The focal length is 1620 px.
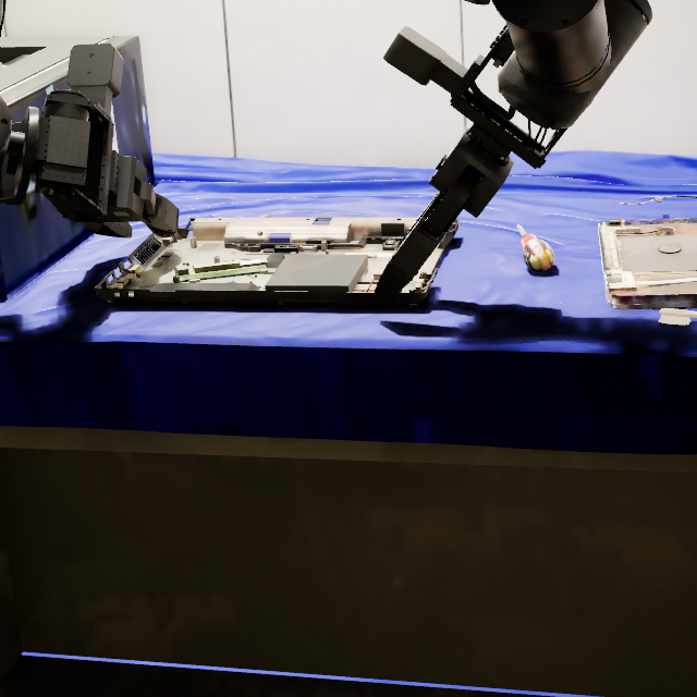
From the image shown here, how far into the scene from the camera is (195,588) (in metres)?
2.305

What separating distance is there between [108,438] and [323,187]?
0.523m

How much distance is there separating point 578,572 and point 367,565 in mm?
289

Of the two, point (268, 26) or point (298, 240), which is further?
point (268, 26)

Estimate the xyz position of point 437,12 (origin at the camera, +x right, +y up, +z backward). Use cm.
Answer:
(10.5, 39.9, -192.6)

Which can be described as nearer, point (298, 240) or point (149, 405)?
point (149, 405)

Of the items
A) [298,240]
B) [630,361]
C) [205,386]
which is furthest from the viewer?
[298,240]

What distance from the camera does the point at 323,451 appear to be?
1538 millimetres

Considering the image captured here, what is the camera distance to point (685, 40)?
6.137ft

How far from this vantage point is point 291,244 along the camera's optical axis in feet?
5.715

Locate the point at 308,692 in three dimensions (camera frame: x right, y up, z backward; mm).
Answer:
(-56, -483, -2277)

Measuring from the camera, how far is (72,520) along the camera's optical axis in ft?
7.585

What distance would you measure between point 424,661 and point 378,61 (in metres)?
0.840

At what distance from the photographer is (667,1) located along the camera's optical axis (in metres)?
1.859

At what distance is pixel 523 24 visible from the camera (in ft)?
3.808

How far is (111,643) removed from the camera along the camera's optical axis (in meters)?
2.374

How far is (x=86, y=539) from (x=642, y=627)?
0.788m
